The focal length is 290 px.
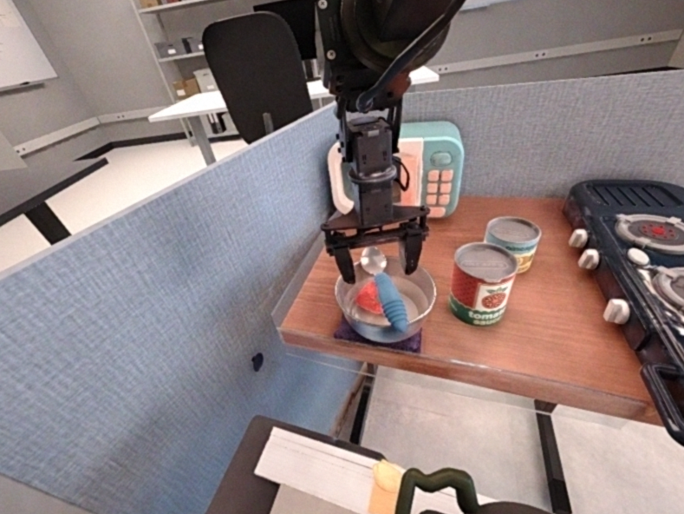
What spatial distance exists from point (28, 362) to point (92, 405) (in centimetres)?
8.6

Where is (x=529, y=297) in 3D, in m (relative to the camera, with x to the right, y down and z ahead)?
(0.243, 0.052, 0.401)

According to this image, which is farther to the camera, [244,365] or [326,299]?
[244,365]

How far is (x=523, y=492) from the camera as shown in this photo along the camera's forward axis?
0.82m

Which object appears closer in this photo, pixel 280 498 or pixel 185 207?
pixel 280 498

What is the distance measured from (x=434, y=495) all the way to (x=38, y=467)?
1.211 ft

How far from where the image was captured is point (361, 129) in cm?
21.9

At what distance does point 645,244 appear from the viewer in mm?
386

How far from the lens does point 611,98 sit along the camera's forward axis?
46.7cm

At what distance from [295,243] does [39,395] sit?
38.2 centimetres

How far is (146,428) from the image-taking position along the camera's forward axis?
37.1 centimetres

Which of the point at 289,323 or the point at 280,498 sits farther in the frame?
the point at 289,323

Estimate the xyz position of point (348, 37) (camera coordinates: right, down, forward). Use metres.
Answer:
(0.002, -0.099, 0.129)

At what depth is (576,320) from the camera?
0.37m

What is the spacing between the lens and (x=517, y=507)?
0.519 feet

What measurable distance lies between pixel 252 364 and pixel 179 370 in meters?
0.15

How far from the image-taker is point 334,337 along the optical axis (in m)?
0.38
